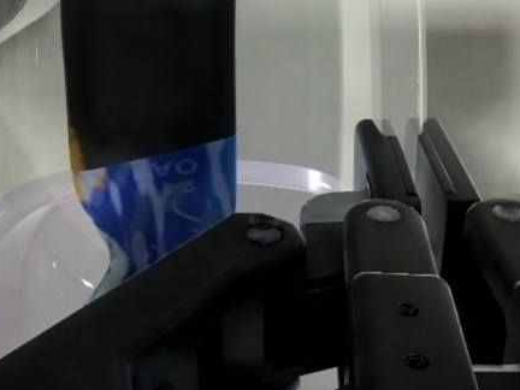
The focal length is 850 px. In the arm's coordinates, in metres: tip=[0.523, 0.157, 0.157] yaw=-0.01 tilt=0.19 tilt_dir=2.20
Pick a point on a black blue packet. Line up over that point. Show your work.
Black blue packet: at (131, 113)
Going straight down, the gripper lands at: (377, 60)
Offset right in the picture: about -0.064 m
Offset up in the picture: about -0.001 m
Picture right, in the arm's axes = (cos(yaw), sin(yaw)) = (cos(-0.01), sin(-0.01)) = (1.000, -0.010)
Picture up, in the arm's axes = (-sin(yaw), cos(yaw)) = (0.010, 1.000)
Move = offset right * picture right + offset up * picture up = -0.064 * (1.000, -0.010) + (-0.001) * (0.010, 1.000) = (-0.064, 0.000) m
Target = tip + move = (0.523, 0.157) + (-0.064, 0.000) = (0.459, 0.157) m
Length of the move = sqrt((-0.064)^2 + 0.000^2) = 0.064 m
Lined up before the move (within 0.02 m)? 0.064 >= 0.02, so no
